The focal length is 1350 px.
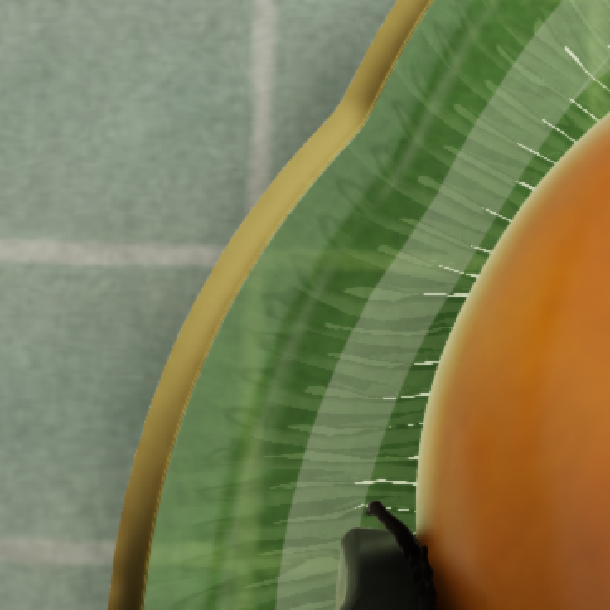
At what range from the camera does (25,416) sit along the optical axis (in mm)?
171

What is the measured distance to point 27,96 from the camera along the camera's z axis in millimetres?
183

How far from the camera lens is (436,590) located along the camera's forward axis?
0.340ft

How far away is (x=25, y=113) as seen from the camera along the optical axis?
0.182 metres

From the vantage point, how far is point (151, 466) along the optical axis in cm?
13.0

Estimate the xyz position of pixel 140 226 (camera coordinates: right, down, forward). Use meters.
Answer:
(-0.022, -0.010, 0.179)

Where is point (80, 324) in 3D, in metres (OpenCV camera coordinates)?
(-0.029, 0.002, 0.175)

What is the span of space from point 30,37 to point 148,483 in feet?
0.261

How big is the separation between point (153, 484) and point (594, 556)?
0.052 metres

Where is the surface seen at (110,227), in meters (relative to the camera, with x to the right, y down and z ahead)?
(-0.026, -0.010, 0.179)

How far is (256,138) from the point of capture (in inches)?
7.19

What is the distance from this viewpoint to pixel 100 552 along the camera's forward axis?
16.8cm

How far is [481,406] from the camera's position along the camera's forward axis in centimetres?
10.2

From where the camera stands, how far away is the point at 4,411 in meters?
0.171
